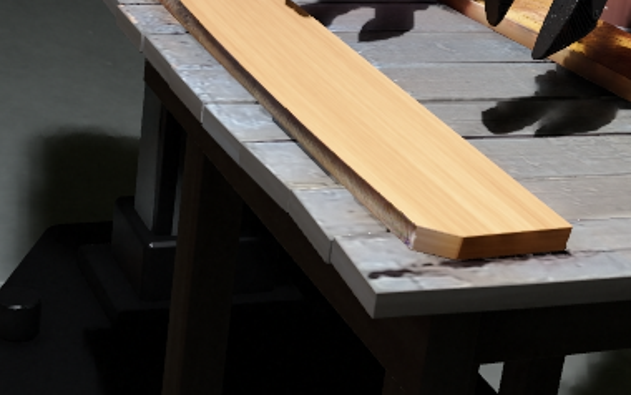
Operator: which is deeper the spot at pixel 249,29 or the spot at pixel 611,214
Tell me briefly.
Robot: The spot at pixel 249,29 is further.
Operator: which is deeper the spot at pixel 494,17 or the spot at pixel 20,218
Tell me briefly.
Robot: The spot at pixel 20,218 is further.
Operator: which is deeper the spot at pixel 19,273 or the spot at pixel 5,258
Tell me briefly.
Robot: The spot at pixel 5,258 is further.
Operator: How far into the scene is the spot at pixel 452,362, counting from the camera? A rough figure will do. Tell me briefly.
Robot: Roughly 3 ft from the viewpoint.
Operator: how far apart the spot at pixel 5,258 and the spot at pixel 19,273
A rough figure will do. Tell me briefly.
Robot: ~2 ft
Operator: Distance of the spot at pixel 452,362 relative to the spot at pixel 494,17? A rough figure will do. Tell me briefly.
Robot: Just about 1 ft.
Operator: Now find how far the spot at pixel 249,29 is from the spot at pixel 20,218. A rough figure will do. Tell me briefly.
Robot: Roughly 5 ft in a straight line.
